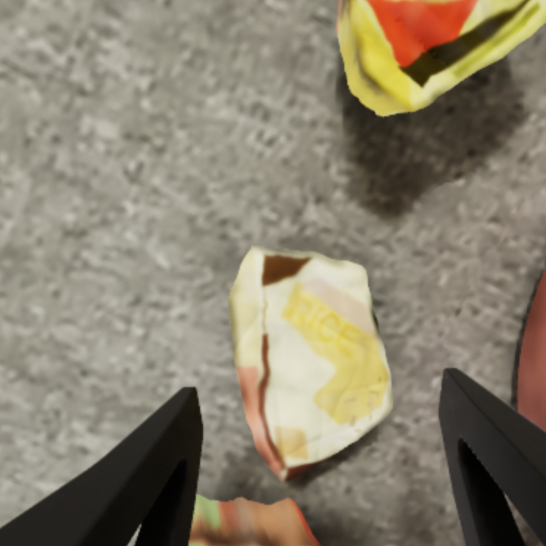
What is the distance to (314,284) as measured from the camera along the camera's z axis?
0.490ft

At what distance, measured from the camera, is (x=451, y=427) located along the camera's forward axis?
0.103 metres

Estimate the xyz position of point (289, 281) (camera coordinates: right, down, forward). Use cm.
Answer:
(0.5, 0.3, 14.8)

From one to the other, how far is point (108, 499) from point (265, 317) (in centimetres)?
8.0

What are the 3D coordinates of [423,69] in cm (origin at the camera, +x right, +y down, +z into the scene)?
(3.8, -5.2, 12.5)

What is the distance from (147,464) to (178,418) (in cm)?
1.6

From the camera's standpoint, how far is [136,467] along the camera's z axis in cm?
7.9

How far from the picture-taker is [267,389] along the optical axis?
14.9cm

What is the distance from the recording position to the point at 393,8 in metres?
0.120

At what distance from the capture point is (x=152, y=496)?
0.279ft

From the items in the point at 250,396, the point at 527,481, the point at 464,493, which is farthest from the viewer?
the point at 250,396

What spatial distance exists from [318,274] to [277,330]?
2.0 centimetres

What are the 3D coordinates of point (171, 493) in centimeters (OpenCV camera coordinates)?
(-2.0, 4.3, 10.2)

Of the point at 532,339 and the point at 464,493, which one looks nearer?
the point at 464,493

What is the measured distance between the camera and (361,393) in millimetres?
150

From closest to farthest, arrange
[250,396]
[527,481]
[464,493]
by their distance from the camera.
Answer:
[527,481], [464,493], [250,396]

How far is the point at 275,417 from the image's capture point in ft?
0.480

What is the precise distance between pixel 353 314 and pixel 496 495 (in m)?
0.066

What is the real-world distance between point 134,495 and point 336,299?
85mm

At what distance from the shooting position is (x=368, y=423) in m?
0.149

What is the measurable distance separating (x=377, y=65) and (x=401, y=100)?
1.0 cm

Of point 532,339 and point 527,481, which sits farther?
point 532,339

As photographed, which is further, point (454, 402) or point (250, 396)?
point (250, 396)
